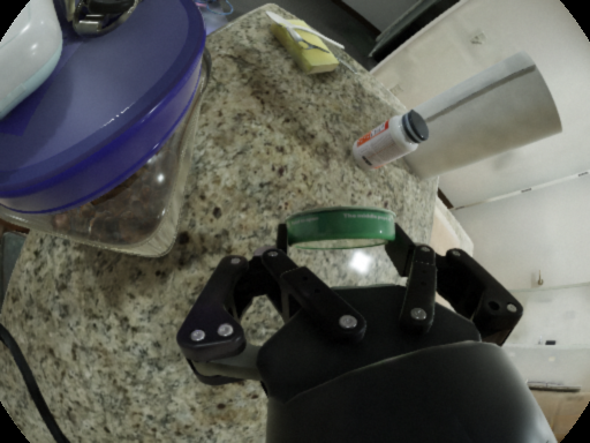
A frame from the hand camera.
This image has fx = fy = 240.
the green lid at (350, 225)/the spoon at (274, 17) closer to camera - The green lid
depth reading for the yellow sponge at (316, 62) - 30.2 centimeters
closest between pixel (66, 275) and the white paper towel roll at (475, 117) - Pixel (66, 275)
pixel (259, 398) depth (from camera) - 20.5 centimeters
